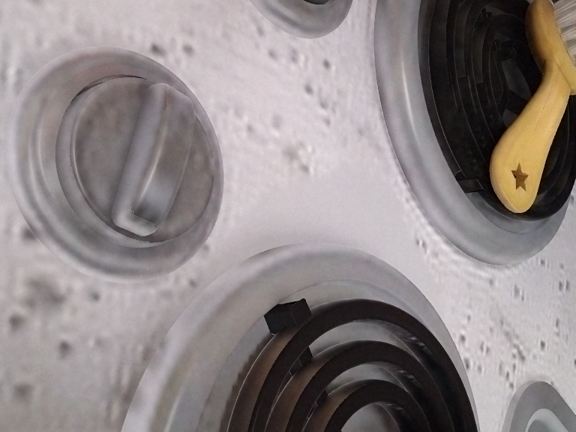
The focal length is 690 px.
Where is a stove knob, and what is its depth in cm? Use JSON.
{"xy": [124, 150], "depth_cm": 14.7}
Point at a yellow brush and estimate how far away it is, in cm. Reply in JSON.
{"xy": [558, 18], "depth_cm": 26.3}
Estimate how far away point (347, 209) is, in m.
0.21
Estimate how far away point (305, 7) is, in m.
0.20
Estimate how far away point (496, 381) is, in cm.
25.9
